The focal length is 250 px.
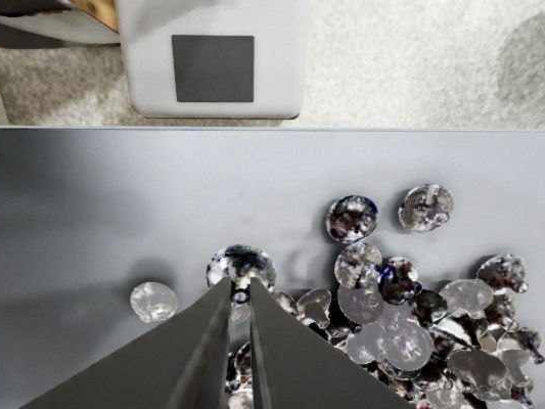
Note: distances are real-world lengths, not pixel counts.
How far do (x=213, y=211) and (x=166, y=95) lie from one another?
2.003 ft

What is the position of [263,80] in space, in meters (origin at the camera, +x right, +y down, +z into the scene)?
(-0.026, -0.317, 0.644)

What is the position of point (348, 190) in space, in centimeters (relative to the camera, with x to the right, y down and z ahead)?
(4.3, -0.8, 15.1)

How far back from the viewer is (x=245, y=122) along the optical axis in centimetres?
85.3

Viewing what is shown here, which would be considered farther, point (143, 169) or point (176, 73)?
point (176, 73)

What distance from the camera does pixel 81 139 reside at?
126 millimetres

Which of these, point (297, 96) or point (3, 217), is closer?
point (3, 217)

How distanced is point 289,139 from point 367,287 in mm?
104

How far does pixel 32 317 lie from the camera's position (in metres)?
0.162

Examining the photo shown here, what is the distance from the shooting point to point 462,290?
0.559 feet

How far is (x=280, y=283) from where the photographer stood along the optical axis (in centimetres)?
17.0

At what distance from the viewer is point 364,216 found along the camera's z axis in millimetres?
146

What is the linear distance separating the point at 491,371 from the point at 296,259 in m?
0.139

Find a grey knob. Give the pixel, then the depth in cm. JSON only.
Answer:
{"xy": [408, 334], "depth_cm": 16.8}

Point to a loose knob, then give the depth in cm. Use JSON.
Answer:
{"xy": [361, 218], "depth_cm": 14.3}

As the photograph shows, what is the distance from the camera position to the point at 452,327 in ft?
0.585

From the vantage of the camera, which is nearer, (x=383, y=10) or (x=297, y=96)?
(x=297, y=96)

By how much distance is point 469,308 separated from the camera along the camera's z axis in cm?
16.5

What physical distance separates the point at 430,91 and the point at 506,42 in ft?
0.807
